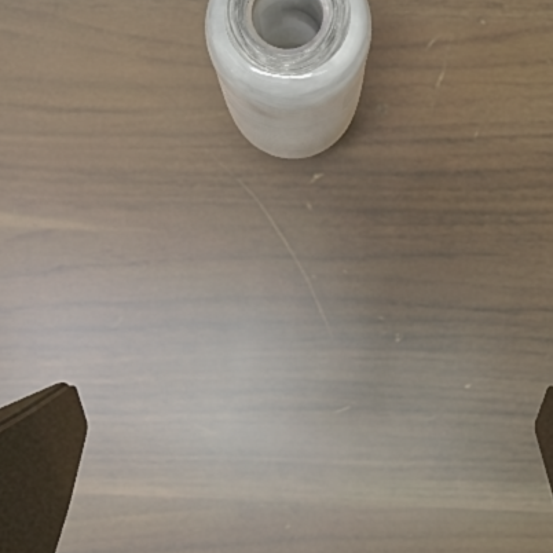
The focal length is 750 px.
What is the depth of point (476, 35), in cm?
31.5
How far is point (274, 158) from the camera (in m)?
0.31
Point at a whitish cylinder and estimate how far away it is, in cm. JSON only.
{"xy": [256, 19], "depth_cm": 22.5}
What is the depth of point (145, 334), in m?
0.31
